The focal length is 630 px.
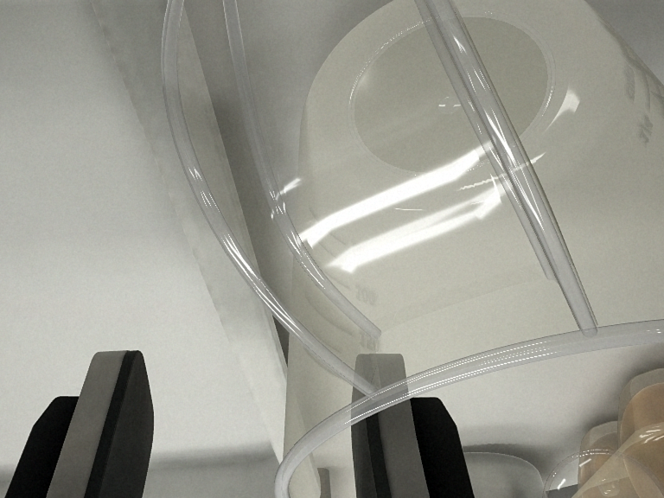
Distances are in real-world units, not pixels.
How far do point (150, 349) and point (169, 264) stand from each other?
50 mm

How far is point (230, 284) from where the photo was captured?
0.143 metres

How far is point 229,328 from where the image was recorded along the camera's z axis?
0.158m

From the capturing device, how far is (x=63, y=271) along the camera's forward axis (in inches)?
6.93

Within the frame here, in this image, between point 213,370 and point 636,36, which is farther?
point 213,370

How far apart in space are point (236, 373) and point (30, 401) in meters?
0.083

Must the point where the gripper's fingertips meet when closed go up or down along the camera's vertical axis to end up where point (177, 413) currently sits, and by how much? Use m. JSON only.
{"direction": "down", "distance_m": 0.045}

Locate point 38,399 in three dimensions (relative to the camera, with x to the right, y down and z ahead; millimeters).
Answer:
(-113, 58, 236)

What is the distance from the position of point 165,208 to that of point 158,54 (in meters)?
0.069

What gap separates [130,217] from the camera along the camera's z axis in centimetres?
16.1

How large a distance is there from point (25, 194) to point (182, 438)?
0.512 feet

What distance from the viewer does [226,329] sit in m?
0.160

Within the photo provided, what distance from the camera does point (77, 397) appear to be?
0.298 feet

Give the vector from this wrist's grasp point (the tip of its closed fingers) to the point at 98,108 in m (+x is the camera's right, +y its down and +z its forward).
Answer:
(-0.037, -0.052, 0.031)

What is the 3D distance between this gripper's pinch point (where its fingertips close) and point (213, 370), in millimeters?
131

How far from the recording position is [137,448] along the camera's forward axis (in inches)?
3.68

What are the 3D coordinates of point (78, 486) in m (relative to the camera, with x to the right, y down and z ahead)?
(-0.031, 0.029, 0.074)

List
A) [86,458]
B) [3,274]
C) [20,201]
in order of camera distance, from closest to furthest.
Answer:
[86,458]
[20,201]
[3,274]

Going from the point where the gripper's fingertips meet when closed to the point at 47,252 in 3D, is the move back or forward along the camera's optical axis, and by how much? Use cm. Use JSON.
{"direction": "forward", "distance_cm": 6.7}

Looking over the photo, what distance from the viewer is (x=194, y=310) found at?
196mm

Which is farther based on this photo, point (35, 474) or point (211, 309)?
point (211, 309)

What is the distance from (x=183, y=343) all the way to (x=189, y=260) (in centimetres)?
4.6

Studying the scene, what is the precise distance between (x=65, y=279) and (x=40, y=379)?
0.217 ft

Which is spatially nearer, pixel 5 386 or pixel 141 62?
pixel 141 62

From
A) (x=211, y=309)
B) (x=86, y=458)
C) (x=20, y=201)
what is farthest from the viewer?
(x=211, y=309)

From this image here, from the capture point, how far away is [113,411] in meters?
0.084

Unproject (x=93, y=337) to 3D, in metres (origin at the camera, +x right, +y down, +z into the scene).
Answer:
(-0.079, 0.029, 0.204)
